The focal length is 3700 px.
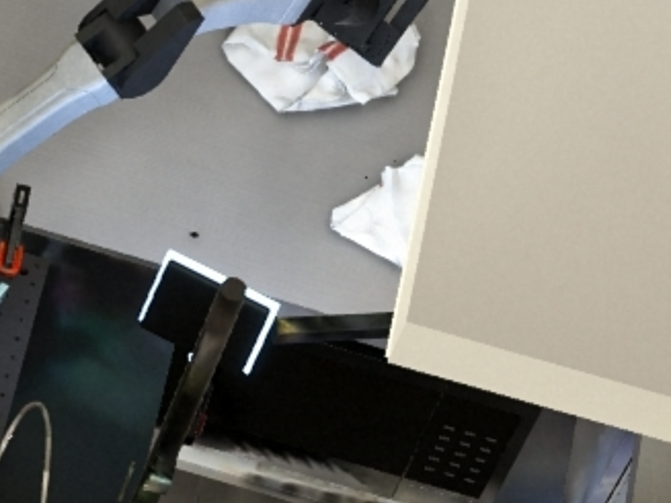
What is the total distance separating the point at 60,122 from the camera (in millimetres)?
3967

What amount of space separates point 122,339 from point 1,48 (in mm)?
441

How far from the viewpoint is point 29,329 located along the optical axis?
4068mm

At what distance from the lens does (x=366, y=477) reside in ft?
15.005

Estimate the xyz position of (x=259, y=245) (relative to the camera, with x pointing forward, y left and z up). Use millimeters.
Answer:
(4272, 88, 7)

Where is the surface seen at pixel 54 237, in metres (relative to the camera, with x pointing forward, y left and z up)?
(4.220, 0.320, 0.016)

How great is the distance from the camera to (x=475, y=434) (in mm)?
4458

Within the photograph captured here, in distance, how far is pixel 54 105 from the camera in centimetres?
394.0

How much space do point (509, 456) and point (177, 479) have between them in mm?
667

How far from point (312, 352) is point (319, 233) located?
0.535ft

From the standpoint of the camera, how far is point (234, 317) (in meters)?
3.545

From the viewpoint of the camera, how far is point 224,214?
4.285 meters

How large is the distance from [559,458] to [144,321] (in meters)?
1.119

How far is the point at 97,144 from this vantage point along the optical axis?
4.299 m

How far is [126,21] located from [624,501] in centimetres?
89.0

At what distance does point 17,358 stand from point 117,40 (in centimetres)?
37.4

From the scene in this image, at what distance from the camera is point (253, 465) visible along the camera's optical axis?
4.593 m

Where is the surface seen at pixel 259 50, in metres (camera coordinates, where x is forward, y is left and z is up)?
(4.411, 0.091, 0.240)
